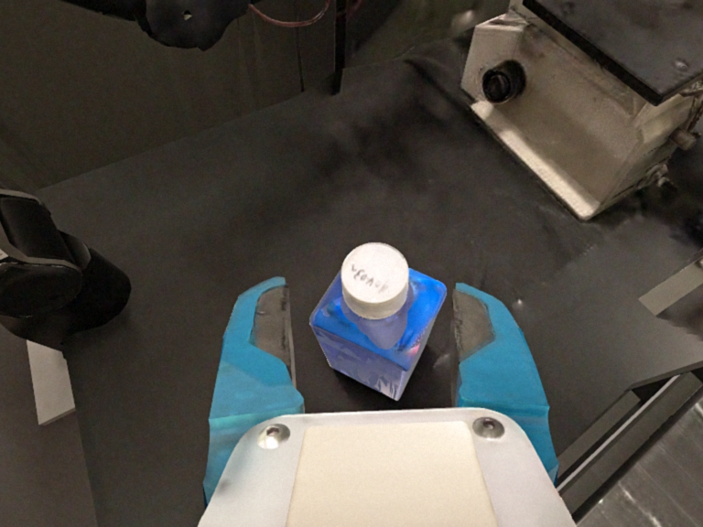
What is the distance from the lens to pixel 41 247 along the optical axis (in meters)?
0.332

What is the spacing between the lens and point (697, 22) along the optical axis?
321 millimetres

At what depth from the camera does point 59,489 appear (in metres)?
0.391

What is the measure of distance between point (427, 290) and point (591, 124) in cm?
29.1

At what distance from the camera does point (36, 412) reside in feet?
1.398

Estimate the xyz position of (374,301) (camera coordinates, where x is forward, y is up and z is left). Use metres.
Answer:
(0.215, -0.021, -0.014)

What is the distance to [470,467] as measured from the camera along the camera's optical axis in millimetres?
51

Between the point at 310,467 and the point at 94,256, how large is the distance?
1.366 feet

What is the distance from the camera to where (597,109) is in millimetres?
379

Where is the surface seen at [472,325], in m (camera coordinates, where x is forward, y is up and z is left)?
(0.144, -0.023, -0.046)

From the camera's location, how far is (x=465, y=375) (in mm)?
113

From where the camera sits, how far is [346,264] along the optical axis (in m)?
0.226

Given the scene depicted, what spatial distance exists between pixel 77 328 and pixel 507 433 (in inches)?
17.66

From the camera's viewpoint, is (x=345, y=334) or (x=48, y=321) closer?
(x=345, y=334)

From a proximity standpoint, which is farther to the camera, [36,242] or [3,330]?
[3,330]

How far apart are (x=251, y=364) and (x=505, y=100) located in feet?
1.534

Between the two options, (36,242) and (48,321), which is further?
(48,321)
